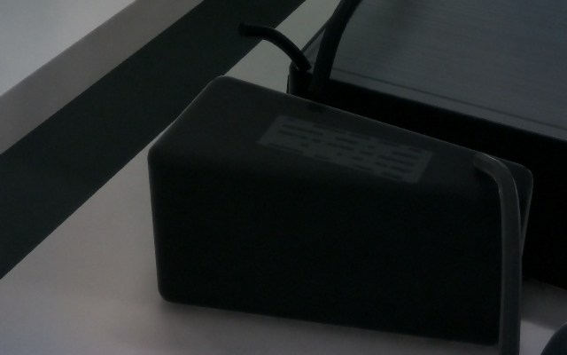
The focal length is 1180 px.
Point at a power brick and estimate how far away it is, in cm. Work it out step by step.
Pixel: (306, 171)
Edges: (312, 322), (342, 110)
Size in the image = sqrt((342 - 312)^2 + (322 - 110)^2) = 214 px
Real size: about 5.9 cm
Depth = focal length * real size / size in the image = 1180 * 5.9 / 214 = 32.5 cm
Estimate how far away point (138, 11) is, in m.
0.41
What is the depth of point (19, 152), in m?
1.65
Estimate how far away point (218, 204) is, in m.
0.31
